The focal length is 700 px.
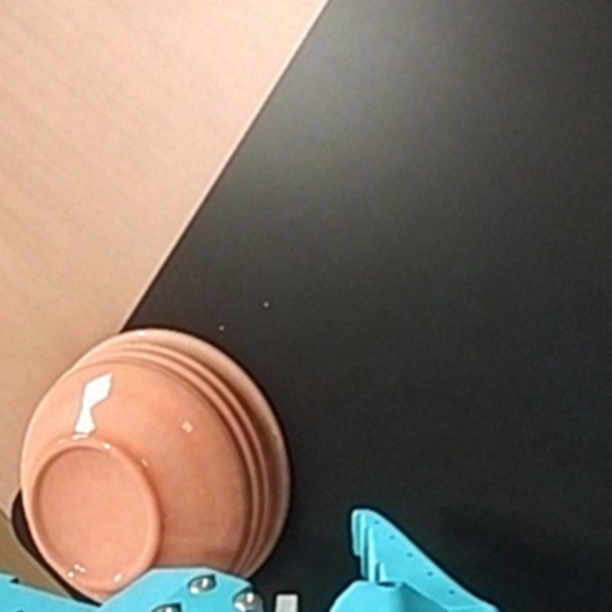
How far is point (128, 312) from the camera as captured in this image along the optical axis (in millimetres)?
274

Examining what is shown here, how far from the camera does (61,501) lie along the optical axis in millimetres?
242

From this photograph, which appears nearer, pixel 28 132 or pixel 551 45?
pixel 551 45

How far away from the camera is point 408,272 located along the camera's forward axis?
9.13 inches

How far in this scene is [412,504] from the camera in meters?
0.24

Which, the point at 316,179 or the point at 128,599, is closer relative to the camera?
the point at 128,599

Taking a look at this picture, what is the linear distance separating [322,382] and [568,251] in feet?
0.31

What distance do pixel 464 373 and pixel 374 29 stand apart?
0.12m

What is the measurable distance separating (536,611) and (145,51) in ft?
0.78

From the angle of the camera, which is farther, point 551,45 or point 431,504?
point 431,504

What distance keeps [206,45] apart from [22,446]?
0.595 feet

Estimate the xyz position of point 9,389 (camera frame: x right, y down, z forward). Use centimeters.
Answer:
(-12.2, 3.4, 30.0)

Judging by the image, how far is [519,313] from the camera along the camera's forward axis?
0.727 feet

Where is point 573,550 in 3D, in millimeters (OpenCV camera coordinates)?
(86, 77, 229)

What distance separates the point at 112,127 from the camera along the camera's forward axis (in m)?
0.26

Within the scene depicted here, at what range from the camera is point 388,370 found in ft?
0.79

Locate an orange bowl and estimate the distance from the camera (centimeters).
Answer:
(95,487), 23.7 centimeters

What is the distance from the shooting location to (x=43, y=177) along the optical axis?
27.8cm
